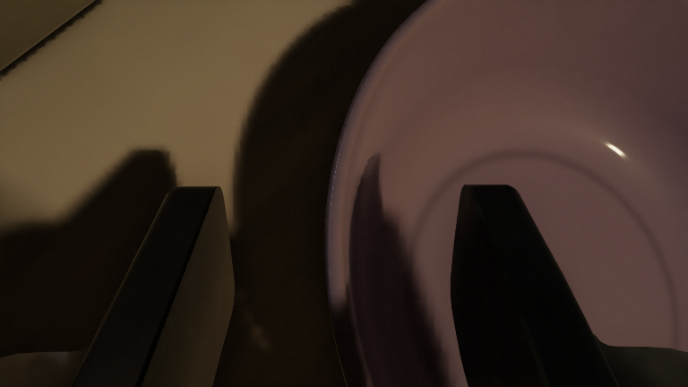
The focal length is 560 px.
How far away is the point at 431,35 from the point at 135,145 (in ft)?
0.204

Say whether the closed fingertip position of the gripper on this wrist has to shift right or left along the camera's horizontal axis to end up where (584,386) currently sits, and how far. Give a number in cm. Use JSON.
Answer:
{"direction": "right", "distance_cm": 1.9}

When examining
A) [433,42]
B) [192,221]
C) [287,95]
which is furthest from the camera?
[287,95]

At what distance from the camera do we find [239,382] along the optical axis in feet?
0.342

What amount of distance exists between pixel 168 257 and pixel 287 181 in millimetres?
60

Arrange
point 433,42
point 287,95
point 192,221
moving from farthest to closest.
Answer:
point 287,95
point 433,42
point 192,221

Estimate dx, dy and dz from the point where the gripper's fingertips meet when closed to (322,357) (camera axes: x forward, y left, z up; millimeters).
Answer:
(29, 4, -26)

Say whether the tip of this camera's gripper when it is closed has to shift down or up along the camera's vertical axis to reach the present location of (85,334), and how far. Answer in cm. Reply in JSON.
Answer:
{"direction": "down", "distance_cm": 1.9}

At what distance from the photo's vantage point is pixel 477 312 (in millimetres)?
68

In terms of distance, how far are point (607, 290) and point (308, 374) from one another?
2.74 inches

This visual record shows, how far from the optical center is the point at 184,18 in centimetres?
12.4

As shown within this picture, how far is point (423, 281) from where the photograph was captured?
0.375 feet

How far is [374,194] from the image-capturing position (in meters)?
0.111

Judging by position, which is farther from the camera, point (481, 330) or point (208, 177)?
point (208, 177)

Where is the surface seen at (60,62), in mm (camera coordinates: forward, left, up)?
(114, 58, 27)

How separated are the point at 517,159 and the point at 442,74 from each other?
3.3 centimetres

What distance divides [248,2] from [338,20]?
0.85 inches

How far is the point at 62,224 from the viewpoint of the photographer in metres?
0.105

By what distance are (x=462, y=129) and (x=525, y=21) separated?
26 mm

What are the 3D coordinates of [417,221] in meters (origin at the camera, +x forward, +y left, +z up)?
(0.118, -0.015, -0.006)

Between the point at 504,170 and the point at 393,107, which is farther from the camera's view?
the point at 504,170

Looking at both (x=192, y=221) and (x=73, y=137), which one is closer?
(x=192, y=221)

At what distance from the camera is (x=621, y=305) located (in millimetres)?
125

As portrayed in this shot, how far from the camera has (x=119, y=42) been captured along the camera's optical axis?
0.119 metres

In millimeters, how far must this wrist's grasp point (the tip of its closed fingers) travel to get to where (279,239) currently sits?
36

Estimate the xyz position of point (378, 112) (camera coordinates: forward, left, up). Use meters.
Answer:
(0.088, -0.005, 0.013)

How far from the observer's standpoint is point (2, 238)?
0.332ft
